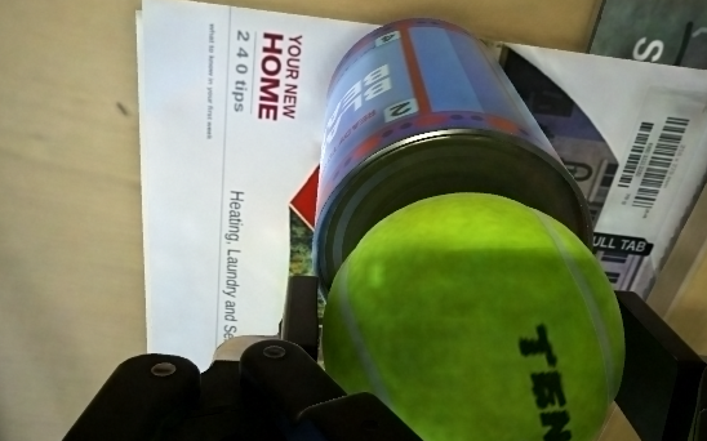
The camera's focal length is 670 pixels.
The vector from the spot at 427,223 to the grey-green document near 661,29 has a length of 17.8 cm.
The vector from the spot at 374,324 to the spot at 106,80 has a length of 19.2 cm.
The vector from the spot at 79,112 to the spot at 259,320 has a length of 12.8 cm.
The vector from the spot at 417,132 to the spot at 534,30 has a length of 12.9 cm.
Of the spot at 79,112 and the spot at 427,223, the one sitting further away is the spot at 79,112.
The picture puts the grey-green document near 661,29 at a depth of 26.1 cm.
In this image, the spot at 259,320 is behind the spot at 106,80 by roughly 5.8 cm.
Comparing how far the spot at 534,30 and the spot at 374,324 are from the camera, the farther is the spot at 534,30.
